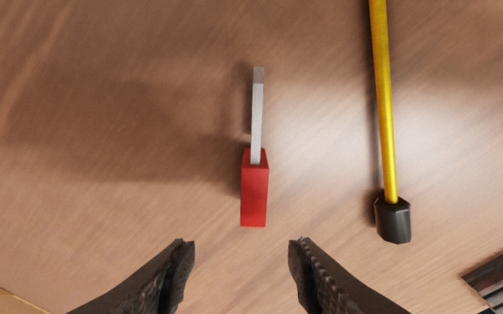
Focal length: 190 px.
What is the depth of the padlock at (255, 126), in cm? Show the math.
Real size ≈ 9.5 cm
Opposite edges: (253, 228), (257, 66)
Size in pixels = √((257 − 253)² + (228 − 66)²) = 162 px
Distance = focal length × real size ÷ size in pixels = 190 × 9.5 ÷ 162 = 11.1 cm
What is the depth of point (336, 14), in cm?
11.7
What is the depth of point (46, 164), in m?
0.15
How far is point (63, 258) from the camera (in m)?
0.18
